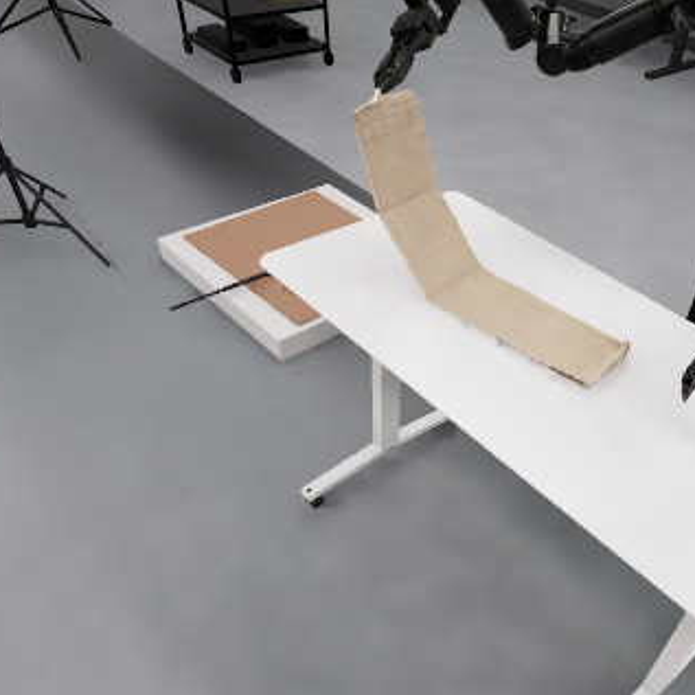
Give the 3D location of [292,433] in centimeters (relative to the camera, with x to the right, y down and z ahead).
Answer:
(-16.9, 29.0, 223.1)

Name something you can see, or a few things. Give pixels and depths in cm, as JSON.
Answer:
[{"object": "tan towel", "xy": [402, 152], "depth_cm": 142.4}]

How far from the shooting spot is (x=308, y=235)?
9.878ft

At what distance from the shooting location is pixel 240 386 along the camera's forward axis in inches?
95.26

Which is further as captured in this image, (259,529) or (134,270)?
(134,270)

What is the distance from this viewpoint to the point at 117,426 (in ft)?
7.52

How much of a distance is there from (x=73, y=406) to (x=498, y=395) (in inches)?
65.57

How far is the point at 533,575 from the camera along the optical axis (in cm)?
174.4

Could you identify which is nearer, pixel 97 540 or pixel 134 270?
pixel 97 540

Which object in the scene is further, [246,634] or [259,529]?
[259,529]

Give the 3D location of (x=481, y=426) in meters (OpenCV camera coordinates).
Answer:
(0.230, 0.138, 1.119)

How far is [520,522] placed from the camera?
1887mm

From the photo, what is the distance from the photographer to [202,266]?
2851 mm

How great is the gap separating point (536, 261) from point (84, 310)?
1902 millimetres

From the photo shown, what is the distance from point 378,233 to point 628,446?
32.11 inches

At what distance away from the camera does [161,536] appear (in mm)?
1936

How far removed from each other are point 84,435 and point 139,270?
0.95 m

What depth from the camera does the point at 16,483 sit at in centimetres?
212.2
